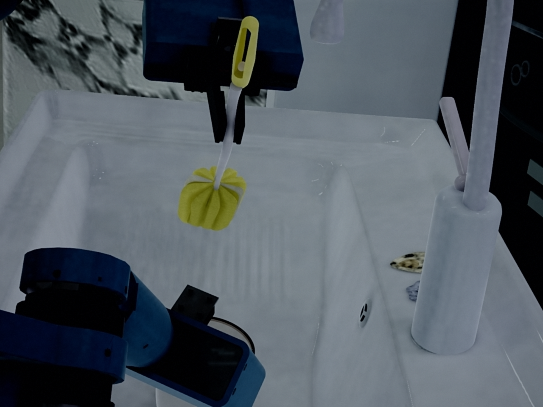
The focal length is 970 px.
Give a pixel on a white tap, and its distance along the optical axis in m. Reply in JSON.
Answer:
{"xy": [449, 297], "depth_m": 0.702}

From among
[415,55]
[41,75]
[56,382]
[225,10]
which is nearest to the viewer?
[56,382]

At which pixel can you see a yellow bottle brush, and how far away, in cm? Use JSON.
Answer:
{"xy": [200, 197], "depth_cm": 88.2}

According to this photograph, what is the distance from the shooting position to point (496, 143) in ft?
4.355

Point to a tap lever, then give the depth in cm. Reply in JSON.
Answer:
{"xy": [457, 151], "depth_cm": 71.1}

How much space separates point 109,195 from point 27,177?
4.92 inches

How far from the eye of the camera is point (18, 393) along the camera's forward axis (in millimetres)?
463

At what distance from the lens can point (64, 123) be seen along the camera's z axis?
1.100m

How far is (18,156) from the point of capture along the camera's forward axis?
960 mm

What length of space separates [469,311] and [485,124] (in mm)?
145

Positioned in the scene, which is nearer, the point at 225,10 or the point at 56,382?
the point at 56,382

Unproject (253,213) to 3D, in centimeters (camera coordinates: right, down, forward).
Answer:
(-2.0, 1.1, 106.2)

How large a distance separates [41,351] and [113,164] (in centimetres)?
63.6

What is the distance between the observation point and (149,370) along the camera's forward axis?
0.634 metres

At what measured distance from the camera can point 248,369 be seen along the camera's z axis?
64.2 centimetres

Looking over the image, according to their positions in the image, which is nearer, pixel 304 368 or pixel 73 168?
pixel 304 368

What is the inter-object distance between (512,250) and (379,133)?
30.5 cm

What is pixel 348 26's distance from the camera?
1346 millimetres

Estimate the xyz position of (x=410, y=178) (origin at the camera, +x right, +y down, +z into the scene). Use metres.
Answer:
(0.149, -0.027, 1.032)

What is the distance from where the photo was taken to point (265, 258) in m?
1.013
